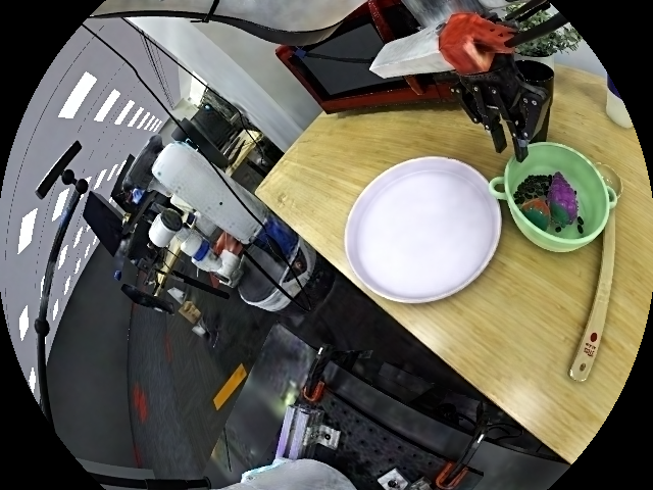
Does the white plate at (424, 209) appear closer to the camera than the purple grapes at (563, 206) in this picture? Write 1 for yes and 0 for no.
0
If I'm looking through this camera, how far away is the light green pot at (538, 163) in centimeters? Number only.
21
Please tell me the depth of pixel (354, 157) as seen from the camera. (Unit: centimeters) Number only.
50
